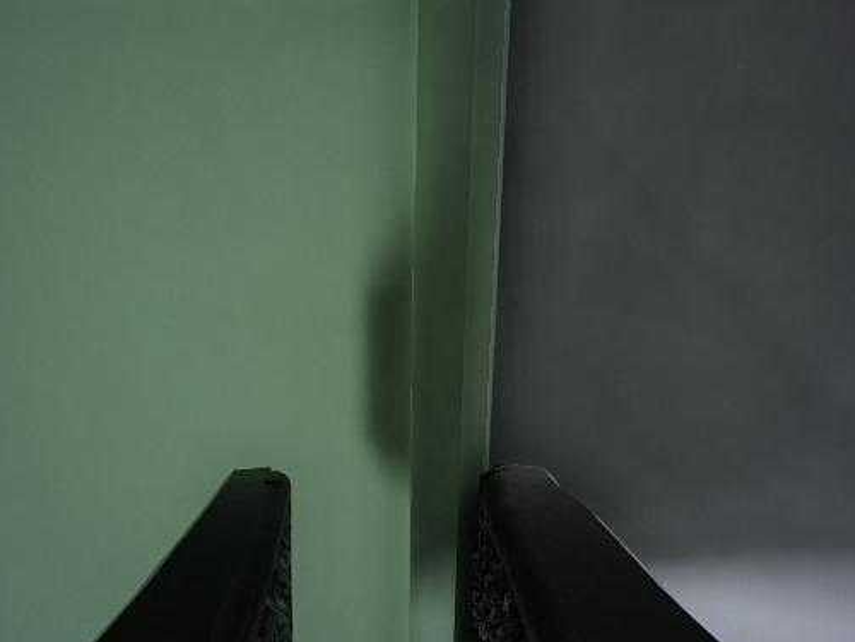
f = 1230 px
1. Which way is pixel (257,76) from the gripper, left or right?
Left.
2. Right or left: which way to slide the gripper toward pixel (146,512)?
Left.
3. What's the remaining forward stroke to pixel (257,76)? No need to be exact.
About 1 in.
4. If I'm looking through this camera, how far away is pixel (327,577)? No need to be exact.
About 6 in.
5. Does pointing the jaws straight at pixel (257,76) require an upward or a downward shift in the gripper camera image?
Up.
